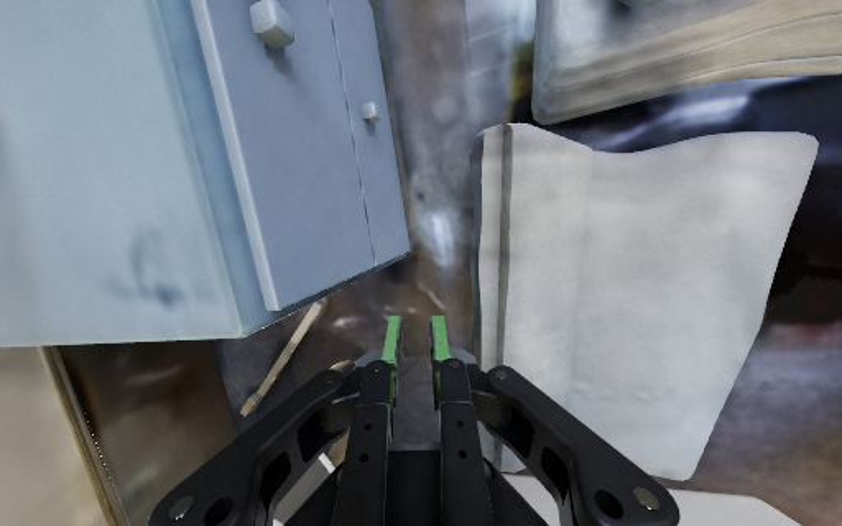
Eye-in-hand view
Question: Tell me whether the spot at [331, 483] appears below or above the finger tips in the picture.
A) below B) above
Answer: A

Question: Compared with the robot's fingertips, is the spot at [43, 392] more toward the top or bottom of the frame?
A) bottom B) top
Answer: A

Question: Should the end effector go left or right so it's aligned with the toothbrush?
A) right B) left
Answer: B

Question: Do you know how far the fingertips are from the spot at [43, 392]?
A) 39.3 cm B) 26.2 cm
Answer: B

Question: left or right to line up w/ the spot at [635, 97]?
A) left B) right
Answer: B

